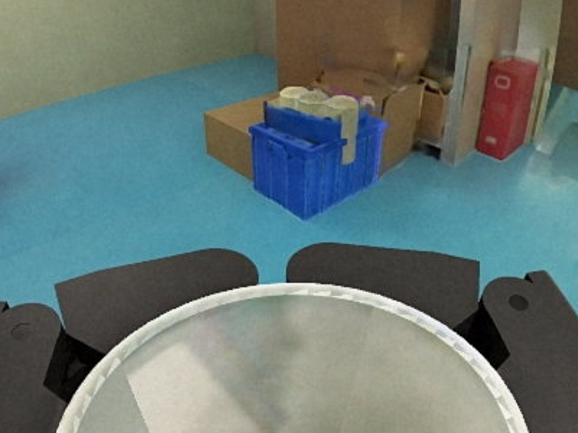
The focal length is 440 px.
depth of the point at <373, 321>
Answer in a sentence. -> It's about 3.7 inches away.
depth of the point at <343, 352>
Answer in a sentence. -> It's about 4.1 inches away.
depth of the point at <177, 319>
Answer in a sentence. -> It's about 3.4 inches away.
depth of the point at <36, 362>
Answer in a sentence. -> It's about 3.3 inches away.
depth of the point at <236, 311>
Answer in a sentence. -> It's about 3.7 inches away.
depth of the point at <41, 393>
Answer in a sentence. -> It's about 3.1 inches away.
